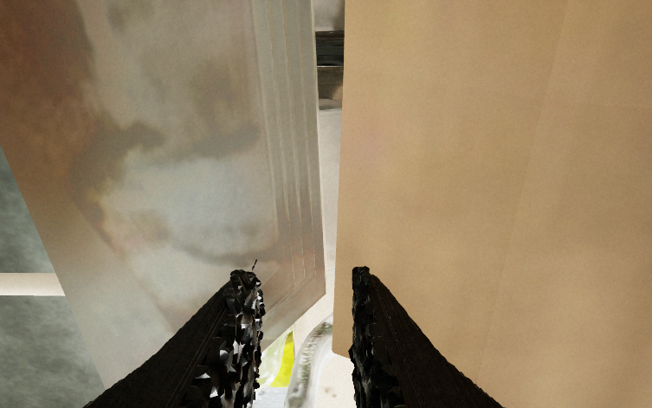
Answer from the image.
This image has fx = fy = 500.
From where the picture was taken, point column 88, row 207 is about 14.0 centimeters away.
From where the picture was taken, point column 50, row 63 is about 11.8 centimeters away.
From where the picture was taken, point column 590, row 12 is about 7.8 centimeters away.
